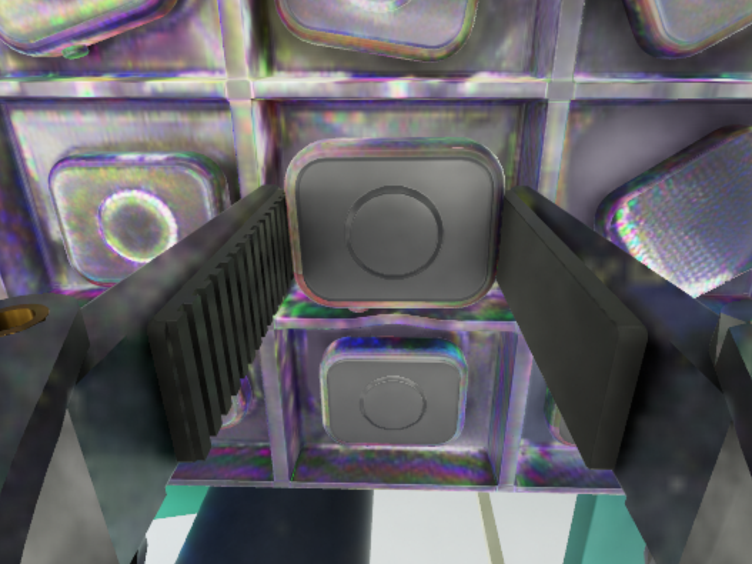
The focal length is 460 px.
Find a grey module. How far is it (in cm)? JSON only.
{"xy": [378, 202], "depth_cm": 9.8}
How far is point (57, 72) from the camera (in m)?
0.124
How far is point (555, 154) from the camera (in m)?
0.114
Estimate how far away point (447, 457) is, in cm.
16.7
